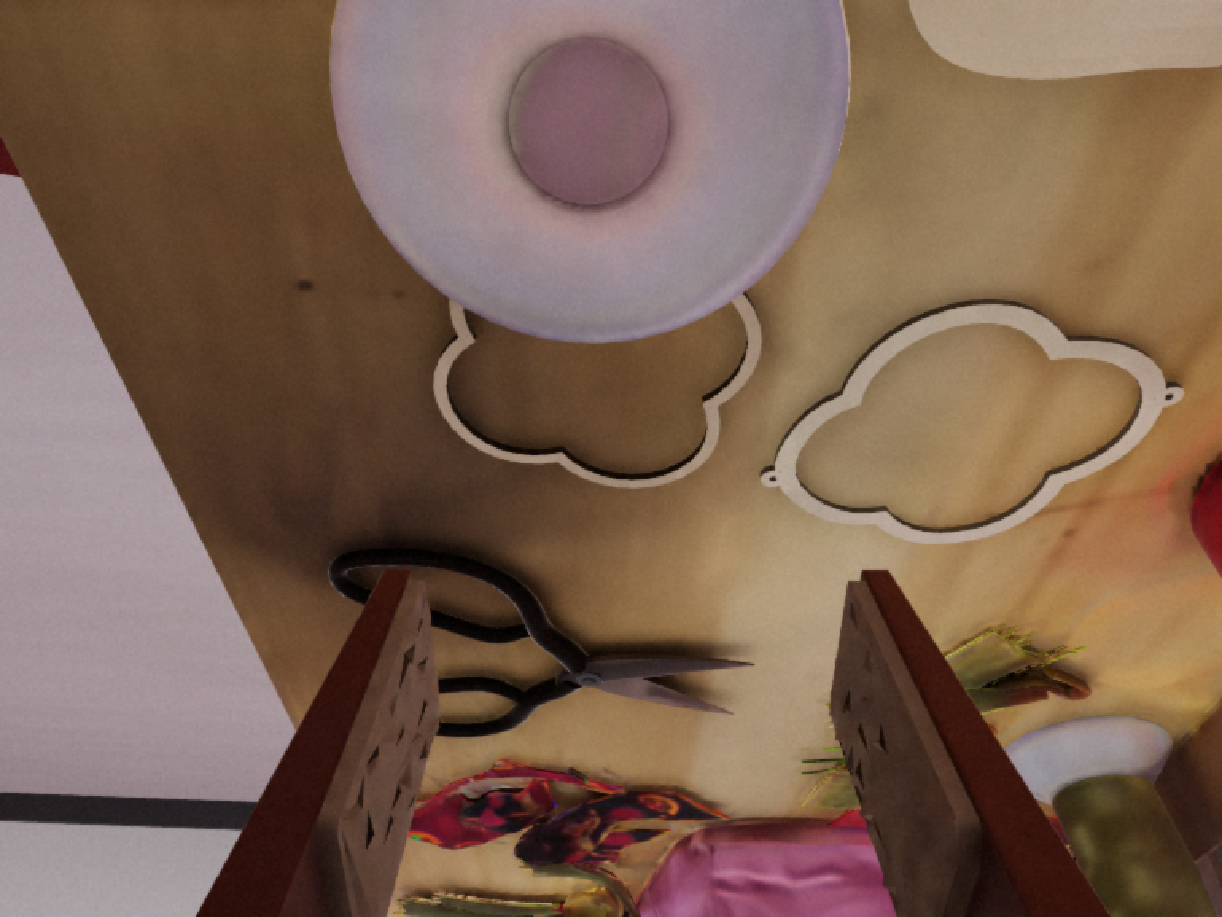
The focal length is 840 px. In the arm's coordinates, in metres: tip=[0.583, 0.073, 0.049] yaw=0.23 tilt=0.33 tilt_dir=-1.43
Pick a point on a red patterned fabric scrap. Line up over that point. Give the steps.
Red patterned fabric scrap: pixel (503, 814)
Going straight down, the gripper lands at: (640, 252)
Error right in the image ≈ -0.054 m
Error up in the image ≈ -0.283 m
Image right, in the arm's axes = (cos(yaw), sin(yaw)) = (cos(0.23), sin(0.23)) = (0.974, 0.228)
Image up, in the arm's axes = (-sin(yaw), cos(yaw)) = (-0.228, 0.974)
Move = error right × image right + error up × image up = -0.054 × (0.974, 0.228) + (-0.283) × (-0.228, 0.974) = (0.012, -0.288) m
New position = tip + move = (0.583, 0.073) + (0.012, -0.288) = (0.595, -0.215) m
Length of the move = √(0.012² + (-0.288)²) = 0.288 m
Lined up to begin with (within 0.02 m)? 0.288 ≥ 0.02, so no
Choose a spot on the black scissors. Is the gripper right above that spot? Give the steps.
Black scissors: pixel (578, 672)
Going straight down, the gripper lands at: (640, 252)
Error right in the image ≈ -0.017 m
Error up in the image ≈ -0.161 m
Image right, in the arm's axes = (cos(yaw), sin(yaw)) = (cos(0.23), sin(0.23)) = (0.974, 0.228)
Image up, in the arm's axes = (-sin(yaw), cos(yaw)) = (-0.228, 0.974)
Move = error right × image right + error up × image up = -0.017 × (0.974, 0.228) + (-0.161) × (-0.228, 0.974) = (0.020, -0.161) m
New position = tip + move = (0.583, 0.073) + (0.020, -0.161) = (0.603, -0.088) m
Length of the move = √(0.020² + (-0.161)²) = 0.162 m
Lined up (within 0.02 m)? 0.162 ≥ 0.02, so no
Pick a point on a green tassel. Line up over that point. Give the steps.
Green tassel: pixel (1006, 659)
Going straight down, the gripper lands at: (640, 252)
Error right in the image ≈ 0.130 m
Error up in the image ≈ -0.153 m
Image right, in the arm's axes = (cos(yaw), sin(yaw)) = (cos(0.23), sin(0.23)) = (0.974, 0.228)
Image up, in the arm's axes = (-sin(yaw), cos(yaw)) = (-0.228, 0.974)
Move = error right × image right + error up × image up = 0.130 × (0.974, 0.228) + (-0.153) × (-0.228, 0.974) = (0.162, -0.119) m
New position = tip + move = (0.583, 0.073) + (0.162, -0.119) = (0.745, -0.046) m
Length of the move = √(0.162² + (-0.119)²) = 0.201 m
Lined up to begin with (within 0.02 m)? 0.201 ≥ 0.02, so no
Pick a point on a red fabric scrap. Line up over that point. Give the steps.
Red fabric scrap: pixel (435, 814)
Going straight down, the gripper lands at: (640, 252)
Error right in the image ≈ -0.088 m
Error up in the image ≈ -0.295 m
Image right, in the arm's axes = (cos(yaw), sin(yaw)) = (cos(0.23), sin(0.23)) = (0.974, 0.228)
Image up, in the arm's axes = (-sin(yaw), cos(yaw)) = (-0.228, 0.974)
Move = error right × image right + error up × image up = -0.088 × (0.974, 0.228) + (-0.295) × (-0.228, 0.974) = (-0.018, -0.307) m
New position = tip + move = (0.583, 0.073) + (-0.018, -0.307) = (0.565, -0.234) m
Length of the move = √((-0.018)² + (-0.307)²) = 0.308 m
Lined up to begin with (within 0.02 m)? 0.308 ≥ 0.02, so no
